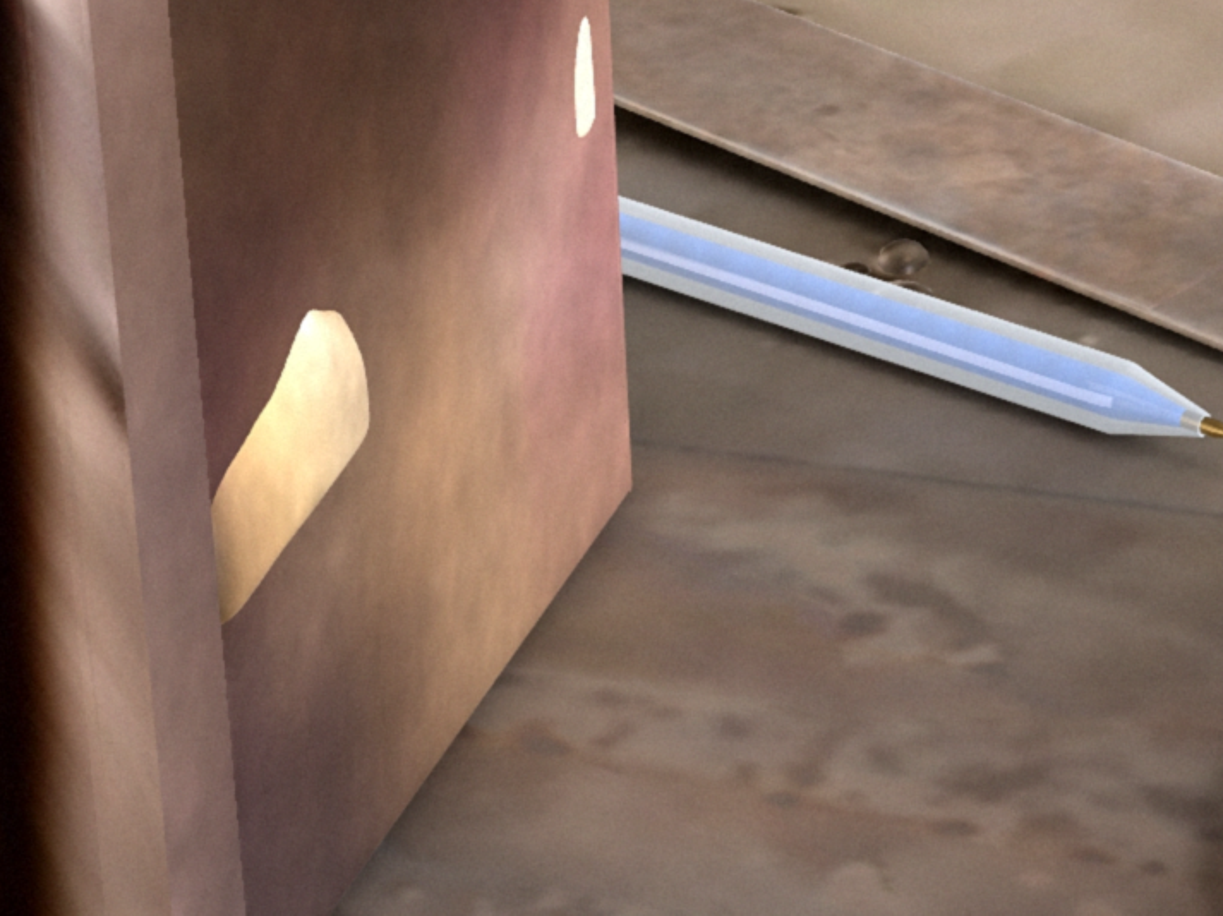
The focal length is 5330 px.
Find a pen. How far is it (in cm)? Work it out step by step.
Position in the image: (666, 254)
Endpoints: (910, 368), (934, 296)
Span in pixels = sqrt((934 - 910)^2 + (368 - 296)^2) = 76 px
Real span ≈ 1.0 cm
Depth = focal length * real span / span in pixels = 5330 * 1.0 / 76 = 70.1 cm
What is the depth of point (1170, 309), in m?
0.725
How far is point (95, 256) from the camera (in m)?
0.516
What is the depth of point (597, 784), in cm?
63.0
